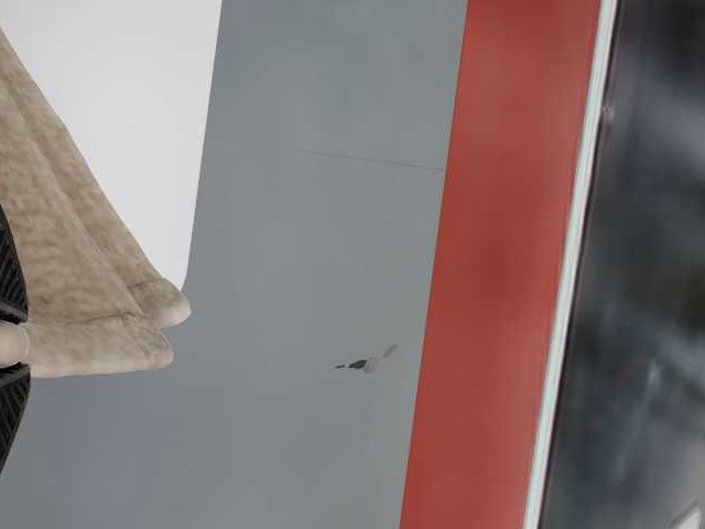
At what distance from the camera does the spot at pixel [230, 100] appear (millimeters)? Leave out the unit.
1648
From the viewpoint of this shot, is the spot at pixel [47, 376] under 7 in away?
no
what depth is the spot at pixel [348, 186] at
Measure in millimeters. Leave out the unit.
1974
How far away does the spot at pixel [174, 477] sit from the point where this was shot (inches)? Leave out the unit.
67.1
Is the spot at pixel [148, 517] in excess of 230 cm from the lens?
no
